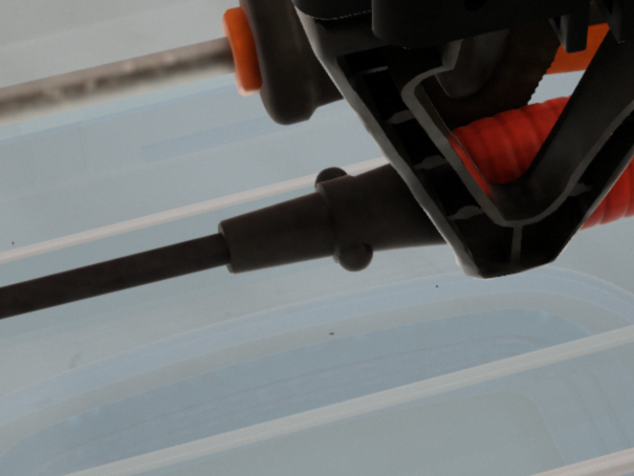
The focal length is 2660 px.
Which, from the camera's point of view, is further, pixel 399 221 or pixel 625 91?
pixel 399 221

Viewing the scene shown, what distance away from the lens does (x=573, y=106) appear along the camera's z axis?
0.345 meters

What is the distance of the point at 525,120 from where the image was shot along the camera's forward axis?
0.363 m

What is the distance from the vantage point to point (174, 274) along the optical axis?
358mm

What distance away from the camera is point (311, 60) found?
16.30 inches

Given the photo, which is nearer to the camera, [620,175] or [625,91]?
[625,91]

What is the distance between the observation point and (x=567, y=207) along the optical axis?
358 millimetres

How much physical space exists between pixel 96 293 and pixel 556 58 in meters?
0.101

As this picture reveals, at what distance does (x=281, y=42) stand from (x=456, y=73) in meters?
0.050

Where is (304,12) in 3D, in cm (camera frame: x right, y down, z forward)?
(-0.1, -2.5, 29.3)

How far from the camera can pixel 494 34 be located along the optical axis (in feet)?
1.195

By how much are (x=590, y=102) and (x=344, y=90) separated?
48 mm

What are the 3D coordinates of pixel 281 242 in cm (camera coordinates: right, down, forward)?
(-0.5, 0.1, 35.8)

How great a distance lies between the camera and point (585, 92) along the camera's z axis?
343 mm

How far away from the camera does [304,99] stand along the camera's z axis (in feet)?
1.368

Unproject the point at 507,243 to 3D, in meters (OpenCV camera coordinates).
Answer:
(0.026, 0.001, 0.361)

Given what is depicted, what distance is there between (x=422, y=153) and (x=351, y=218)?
2.4 centimetres

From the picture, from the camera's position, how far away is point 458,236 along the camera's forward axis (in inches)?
13.85

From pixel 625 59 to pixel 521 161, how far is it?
3.0cm

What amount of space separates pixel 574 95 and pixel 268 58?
0.079 metres

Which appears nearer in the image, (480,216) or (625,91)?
(625,91)
